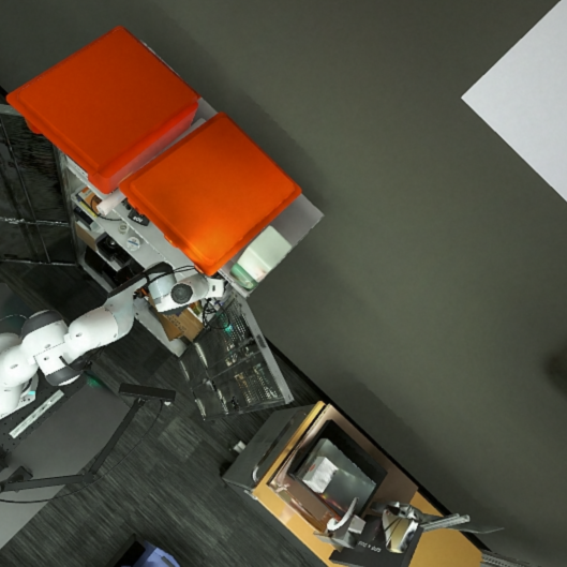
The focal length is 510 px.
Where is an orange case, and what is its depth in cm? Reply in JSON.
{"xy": [242, 189], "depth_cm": 157.6}
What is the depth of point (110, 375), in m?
3.083
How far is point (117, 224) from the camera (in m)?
2.325
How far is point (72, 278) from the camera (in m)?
3.187
